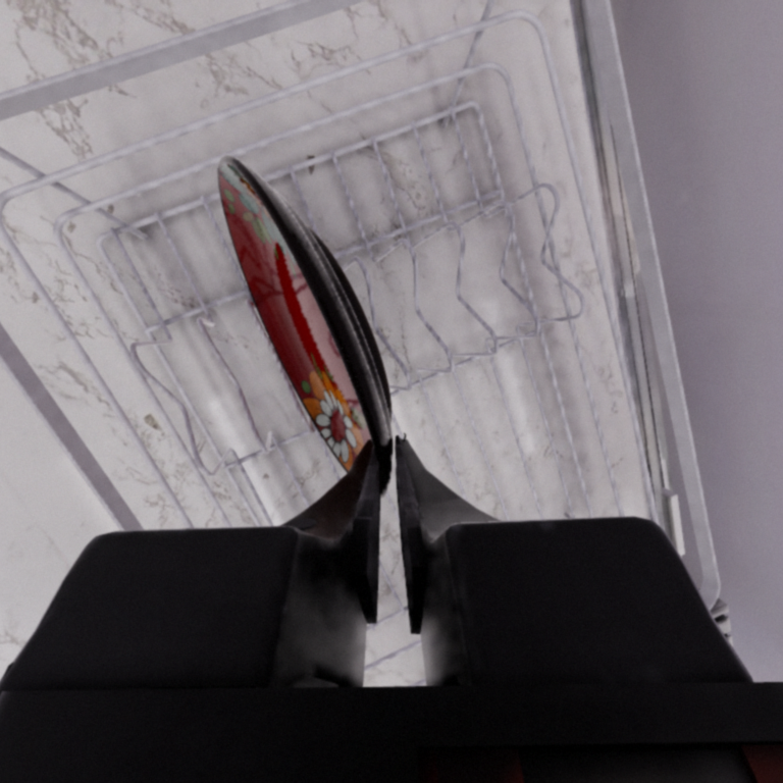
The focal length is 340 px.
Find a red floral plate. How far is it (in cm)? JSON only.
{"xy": [303, 341], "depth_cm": 21.2}
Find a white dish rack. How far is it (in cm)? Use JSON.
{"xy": [218, 37], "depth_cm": 13.8}
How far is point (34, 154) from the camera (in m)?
0.226
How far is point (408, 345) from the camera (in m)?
0.289
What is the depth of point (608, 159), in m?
0.303
